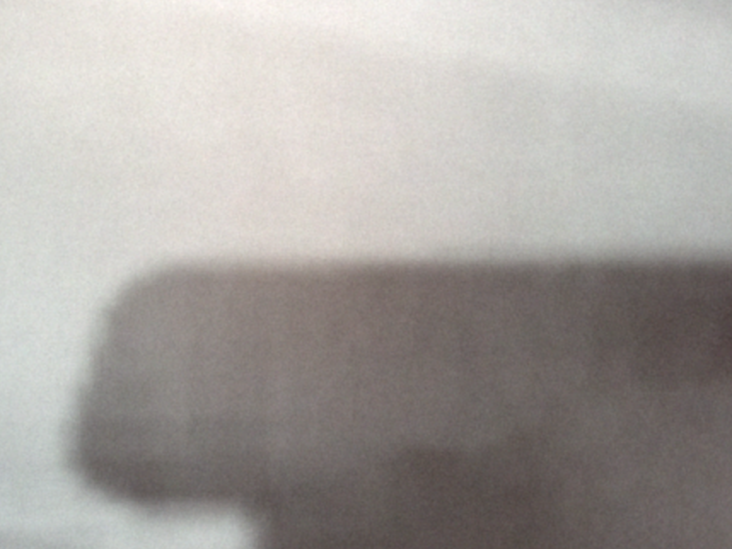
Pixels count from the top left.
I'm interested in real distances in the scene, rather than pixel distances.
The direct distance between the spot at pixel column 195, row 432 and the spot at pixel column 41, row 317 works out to 0.8 inches.
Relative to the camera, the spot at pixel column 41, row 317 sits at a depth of 4.9 inches.
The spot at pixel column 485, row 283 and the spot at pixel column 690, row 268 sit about 0.8 inches from each other.
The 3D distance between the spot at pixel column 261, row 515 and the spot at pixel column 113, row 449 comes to 0.7 inches.
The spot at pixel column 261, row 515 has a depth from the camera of 5.1 inches.
